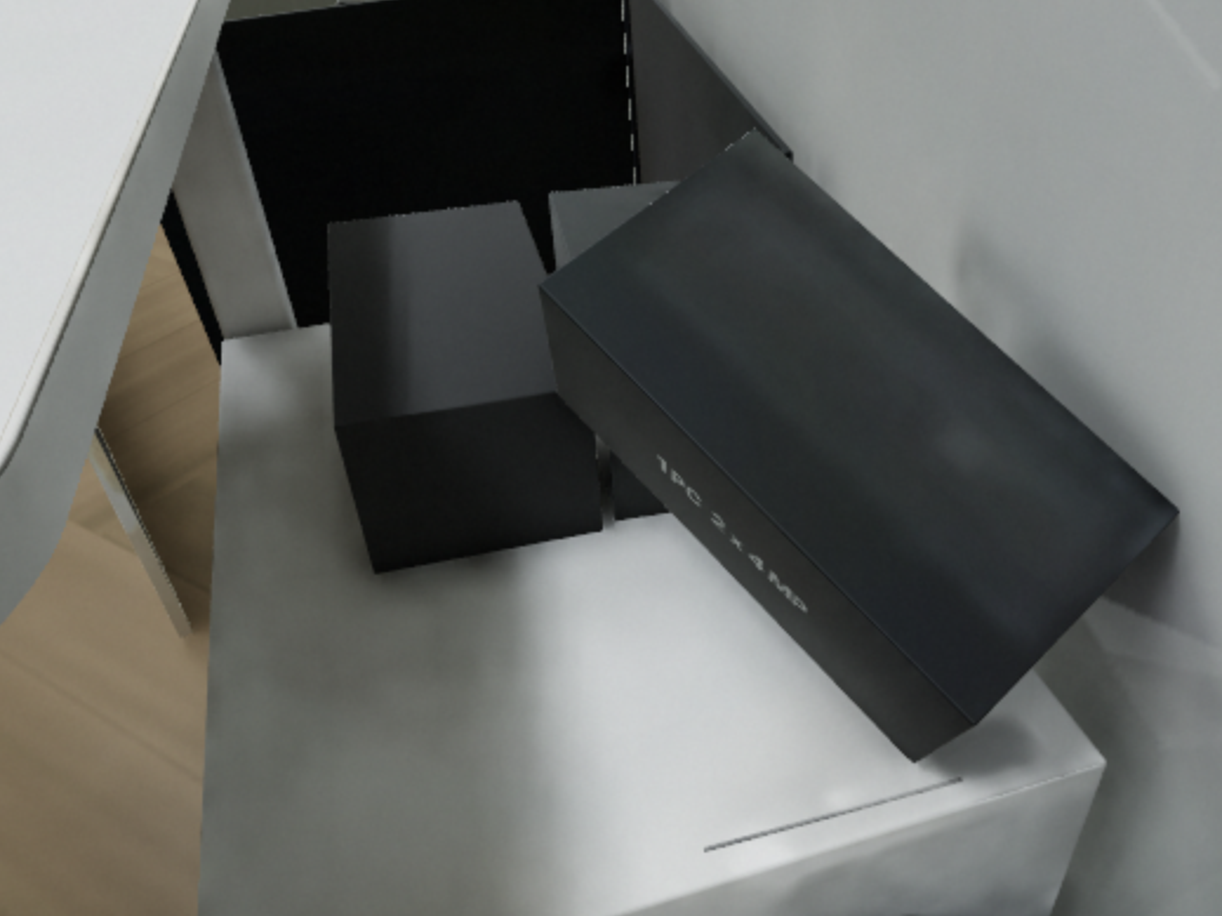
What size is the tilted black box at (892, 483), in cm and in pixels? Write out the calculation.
Real span ~ 19.6 cm
Endpoints: (628, 219), (1054, 645)
Span in the image = sqrt((1054 - 628)**2 + (645 - 219)**2) = 602 px
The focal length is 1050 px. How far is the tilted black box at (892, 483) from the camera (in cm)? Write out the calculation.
Depth = focal length * real span / span in the image = 1050 * 19.6 / 602 = 34.2 cm
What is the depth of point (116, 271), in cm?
27.0
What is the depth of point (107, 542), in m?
1.307
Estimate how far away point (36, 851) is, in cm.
96.4
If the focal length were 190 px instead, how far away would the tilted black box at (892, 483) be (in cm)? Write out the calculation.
Depth = focal length * real span / span in the image = 190 * 19.6 / 602 = 6.2 cm
